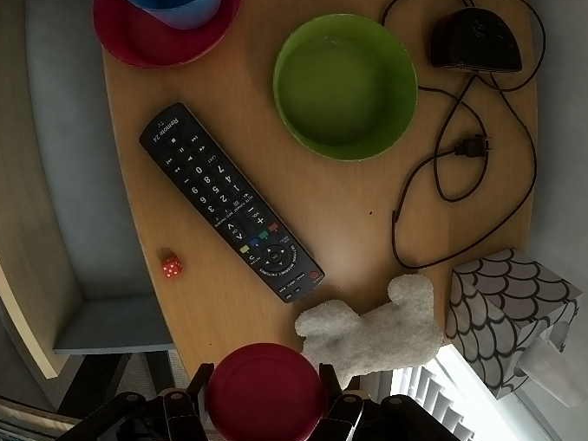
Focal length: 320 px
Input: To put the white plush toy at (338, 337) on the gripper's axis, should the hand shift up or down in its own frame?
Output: Down.
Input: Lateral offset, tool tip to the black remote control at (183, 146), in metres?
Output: 0.071 m left.
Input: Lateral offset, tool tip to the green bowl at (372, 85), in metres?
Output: 0.092 m right.
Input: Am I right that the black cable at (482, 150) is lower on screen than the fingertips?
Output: No.
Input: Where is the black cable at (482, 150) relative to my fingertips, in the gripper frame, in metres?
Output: 0.219 m right, 0.165 m up, 0.118 m forward.
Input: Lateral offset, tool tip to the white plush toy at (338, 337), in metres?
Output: 0.068 m right.
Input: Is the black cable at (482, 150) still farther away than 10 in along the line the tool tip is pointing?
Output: No.
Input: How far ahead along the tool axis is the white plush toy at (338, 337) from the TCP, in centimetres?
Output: About 14.9 cm.
